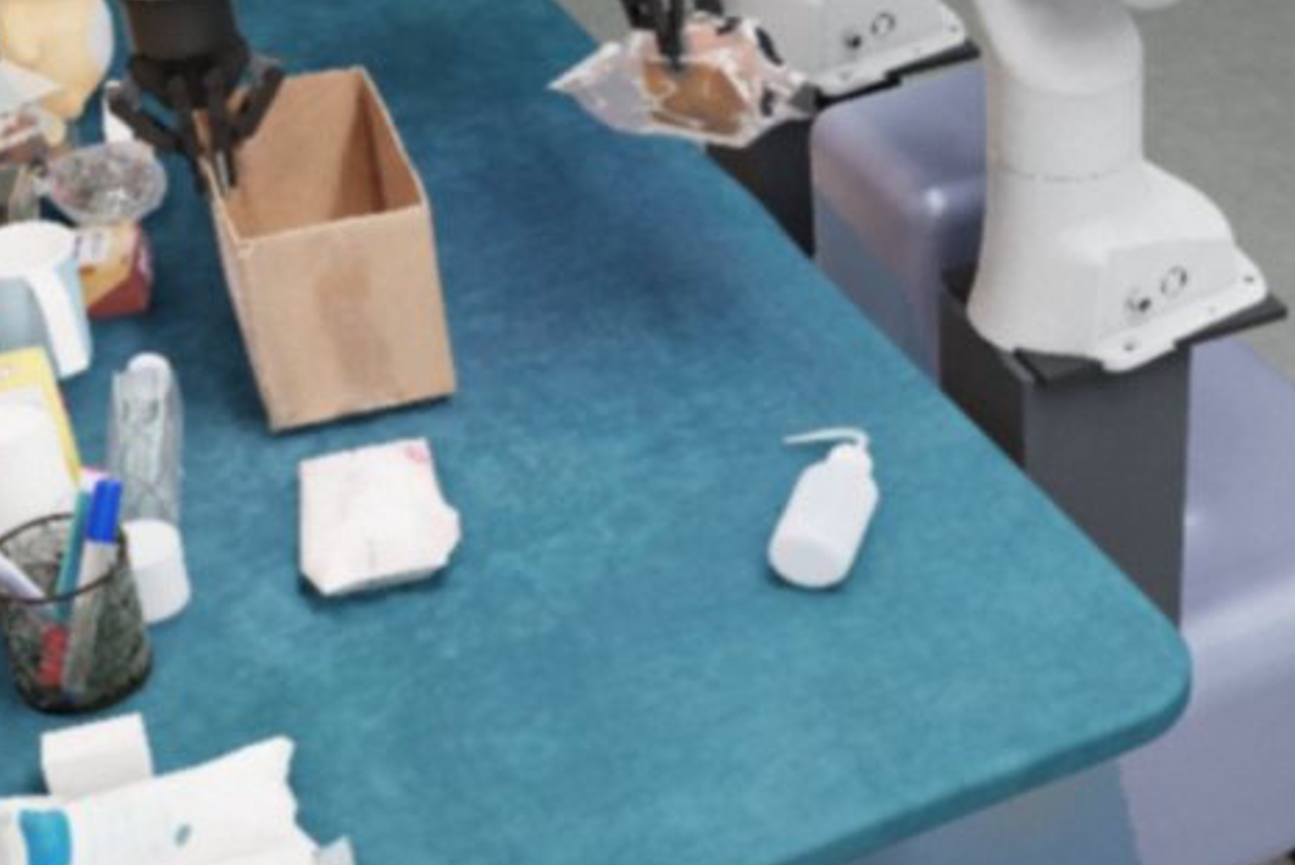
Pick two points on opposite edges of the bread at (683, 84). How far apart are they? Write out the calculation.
Real size ≈ 8.8 cm
Edges: (677, 135), (694, 11)
Size in the image = sqrt((694 - 677)^2 + (135 - 11)^2) = 125 px
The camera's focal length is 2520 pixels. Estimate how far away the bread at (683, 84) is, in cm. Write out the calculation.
Distance from the camera = focal length * real size / size in the image = 2520 * 8.8 / 125 = 177.4 cm
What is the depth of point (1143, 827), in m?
2.140
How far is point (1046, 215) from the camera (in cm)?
178.4
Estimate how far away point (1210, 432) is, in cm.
236.6
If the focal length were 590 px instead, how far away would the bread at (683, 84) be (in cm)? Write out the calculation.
Distance from the camera = focal length * real size / size in the image = 590 * 8.8 / 125 = 41.5 cm
